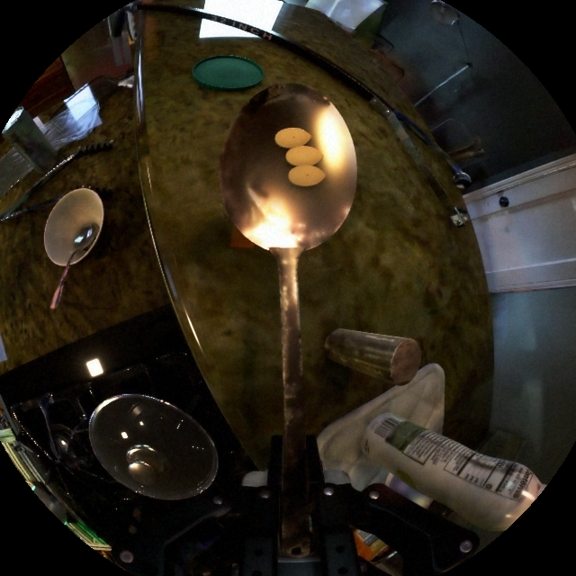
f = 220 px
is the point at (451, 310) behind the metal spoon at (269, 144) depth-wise Yes
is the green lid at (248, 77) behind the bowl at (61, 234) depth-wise No
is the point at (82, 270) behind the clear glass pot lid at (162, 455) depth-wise Yes
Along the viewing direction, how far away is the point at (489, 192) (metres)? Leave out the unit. 0.915
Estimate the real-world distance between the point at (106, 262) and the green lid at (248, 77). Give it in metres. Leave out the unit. 0.325
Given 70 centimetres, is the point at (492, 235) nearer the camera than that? No
